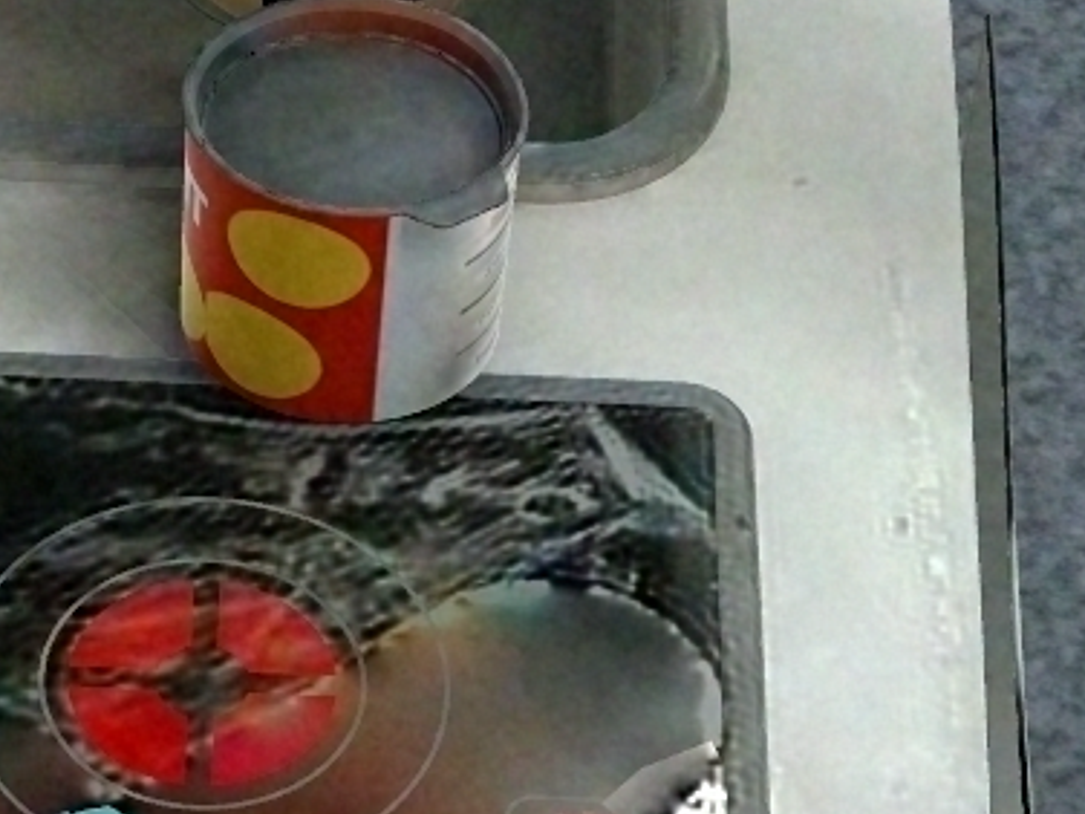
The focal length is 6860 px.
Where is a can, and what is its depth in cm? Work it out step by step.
Pixel: (252, 267)
Endpoints: (182, 269), (501, 294)
Size in pixels = sqrt((501 - 182)^2 + (294 - 269)^2) = 320 px
True size ≈ 6.2 cm
Depth = focal length * true size / size in pixels = 6860 * 6.2 / 320 = 132.9 cm
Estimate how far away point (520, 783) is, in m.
1.264
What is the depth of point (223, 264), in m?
1.305
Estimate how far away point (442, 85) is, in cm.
132.4
